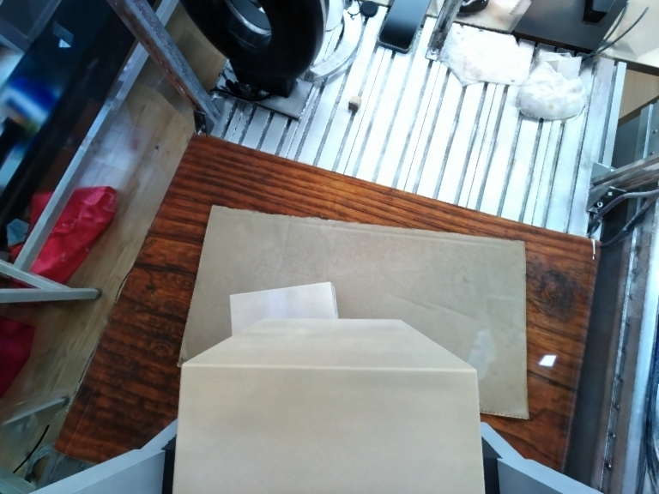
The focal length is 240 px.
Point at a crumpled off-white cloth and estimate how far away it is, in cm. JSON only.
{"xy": [561, 84], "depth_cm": 47.2}
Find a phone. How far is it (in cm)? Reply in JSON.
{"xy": [402, 35], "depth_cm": 51.4}
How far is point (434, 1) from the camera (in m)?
0.554
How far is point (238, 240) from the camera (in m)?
0.450
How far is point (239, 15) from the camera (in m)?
0.420
